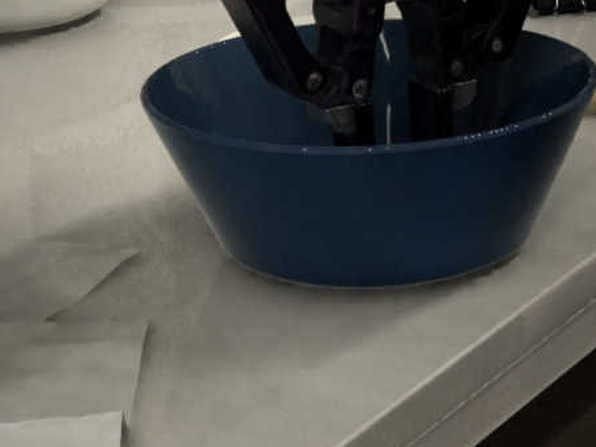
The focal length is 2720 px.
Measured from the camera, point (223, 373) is 0.949m away.
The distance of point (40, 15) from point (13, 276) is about 0.355m.
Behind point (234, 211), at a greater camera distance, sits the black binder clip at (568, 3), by 0.364m.
